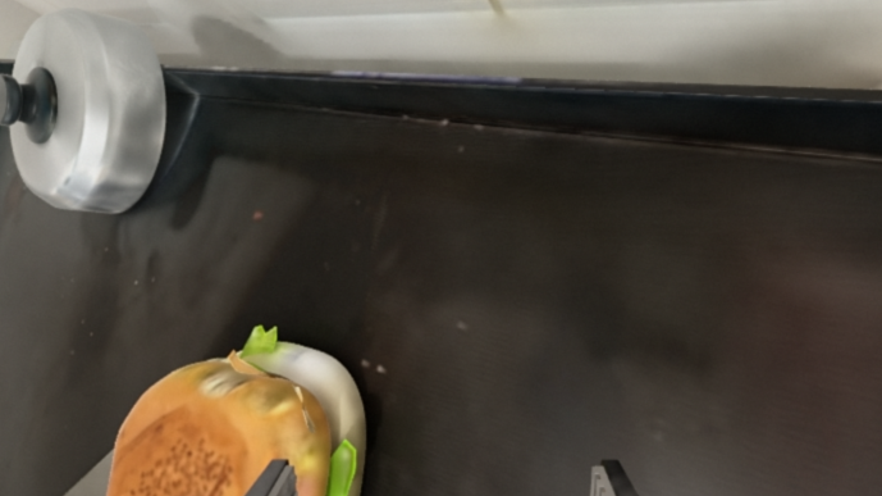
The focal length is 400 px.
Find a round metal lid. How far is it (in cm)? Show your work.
Location: (97, 124)
Edges: (67, 208), (87, 10)
Size in the image = √((87 − 67)² + (208 − 10)²) = 199 px
Actual size ≈ 15.8 cm
Distance from the camera = focal length × actual size / size in the image = 400 × 15.8 / 199 = 31.8 cm
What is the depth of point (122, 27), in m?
0.326
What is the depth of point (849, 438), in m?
0.145
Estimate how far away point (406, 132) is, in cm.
26.4
